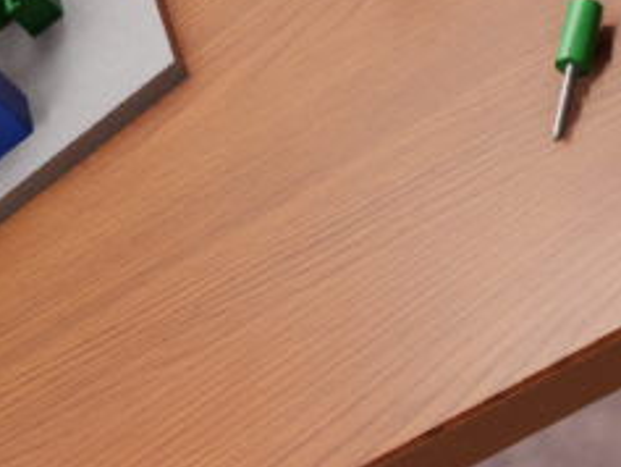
need distance the surface at column 281, row 261 to the surface at column 493, row 460
No need to be exact. Answer: 1.03 m
How far from the surface at column 48, row 326 is the surface at column 35, row 69? No need to be exact. Answer: 0.18 m
camera to the surface at column 493, row 460 longer than camera to the surface at column 48, row 326? Answer: yes
Tell me the distance between the camera and the surface at column 355, row 274. No need to be exact. Answer: 1.05 m
How much extra depth does the surface at column 35, row 69 have over the surface at column 281, row 261? No need to be exact. Answer: 0.21 m
